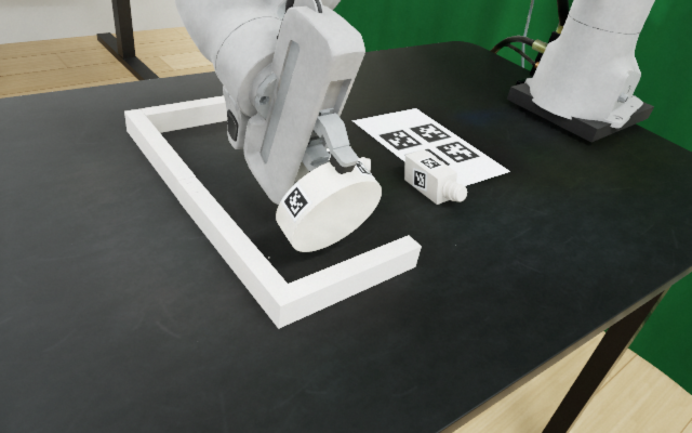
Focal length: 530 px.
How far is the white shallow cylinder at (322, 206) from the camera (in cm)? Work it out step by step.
Real span ≈ 9.5 cm
Endpoints: (284, 234), (370, 173)
Span in pixels = √((370 - 284)² + (234 - 173)²) = 105 px
Depth = focal length × real span / span in pixels = 530 × 9.5 / 105 = 48.0 cm
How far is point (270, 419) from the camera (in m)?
0.397
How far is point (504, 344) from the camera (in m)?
0.488
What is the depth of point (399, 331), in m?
0.483
